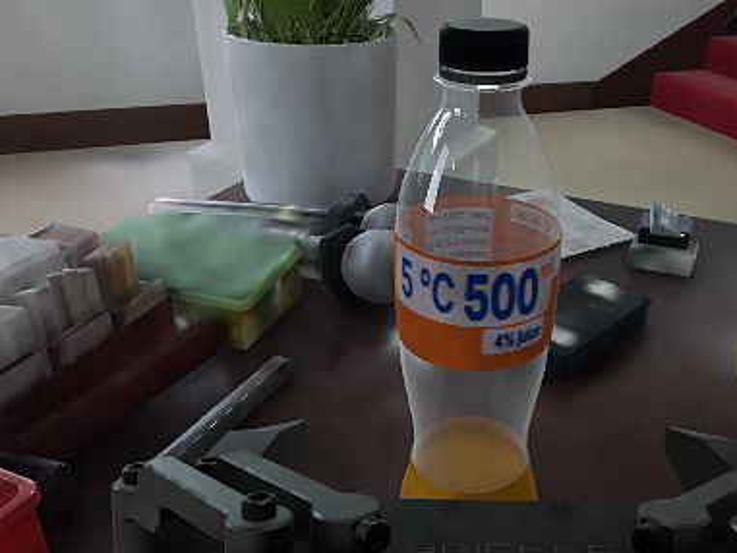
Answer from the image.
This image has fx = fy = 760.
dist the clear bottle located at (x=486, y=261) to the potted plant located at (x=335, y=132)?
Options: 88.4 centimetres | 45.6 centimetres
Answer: 45.6 centimetres
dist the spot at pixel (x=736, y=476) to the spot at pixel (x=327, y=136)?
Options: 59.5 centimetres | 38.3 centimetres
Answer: 59.5 centimetres
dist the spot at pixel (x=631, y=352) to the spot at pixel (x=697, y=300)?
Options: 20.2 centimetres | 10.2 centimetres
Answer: 10.2 centimetres
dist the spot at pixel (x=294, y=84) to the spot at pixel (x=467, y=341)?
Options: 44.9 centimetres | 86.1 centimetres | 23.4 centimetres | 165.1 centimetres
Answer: 44.9 centimetres
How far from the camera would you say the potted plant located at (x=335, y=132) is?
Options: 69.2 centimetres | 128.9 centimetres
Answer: 69.2 centimetres
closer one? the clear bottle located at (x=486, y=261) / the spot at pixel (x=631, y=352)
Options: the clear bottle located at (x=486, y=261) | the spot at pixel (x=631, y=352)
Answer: the clear bottle located at (x=486, y=261)
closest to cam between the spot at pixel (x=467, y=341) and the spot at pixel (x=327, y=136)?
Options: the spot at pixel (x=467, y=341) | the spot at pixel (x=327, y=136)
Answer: the spot at pixel (x=467, y=341)
